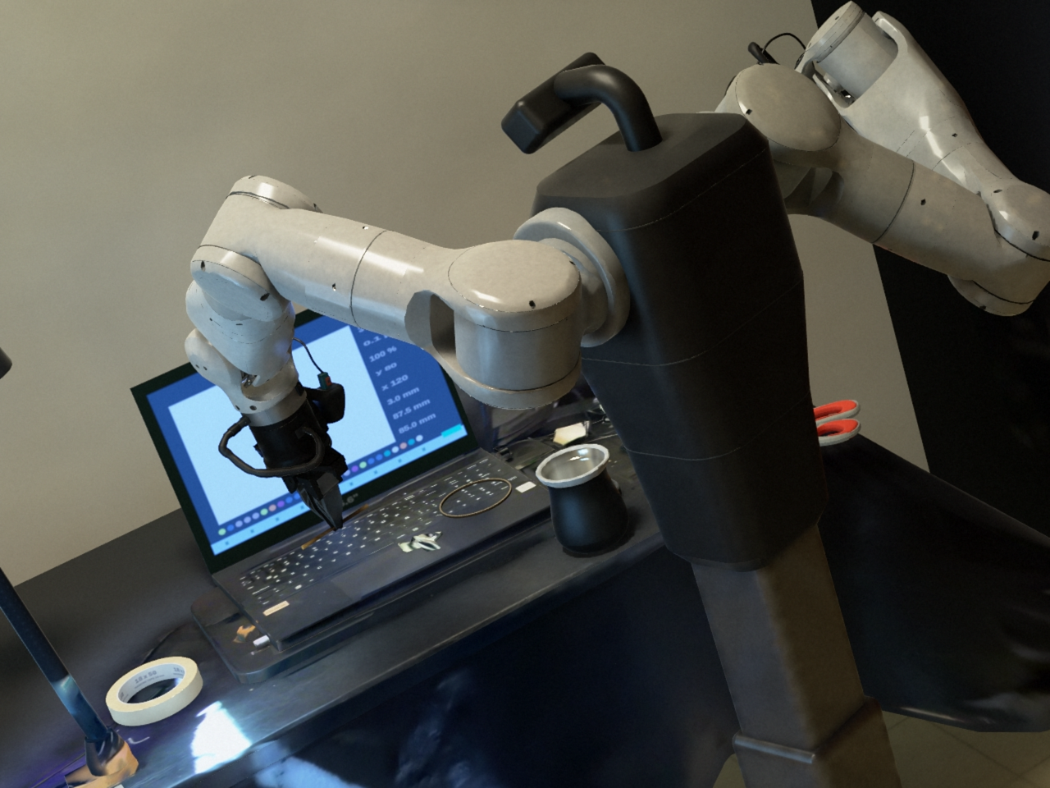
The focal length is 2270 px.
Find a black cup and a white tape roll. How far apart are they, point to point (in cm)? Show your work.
Black cup: at (588, 521), depth ≈ 245.5 cm
White tape roll: at (140, 714), depth ≈ 242.4 cm
Gap in the image plane ≈ 52.0 cm
Depth gap = 245.5 - 242.4 = 3.1 cm
Straight-line distance = √(gap in the image plane² + depth gap²) = √(52.0² + 3.1²) = 52.1 cm
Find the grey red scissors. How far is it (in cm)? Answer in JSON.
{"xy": [850, 426], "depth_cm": 255.3}
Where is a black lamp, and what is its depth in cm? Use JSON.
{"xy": [111, 749], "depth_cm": 232.2}
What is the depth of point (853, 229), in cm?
227.5
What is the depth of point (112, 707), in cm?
244.5
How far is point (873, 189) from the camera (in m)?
2.243
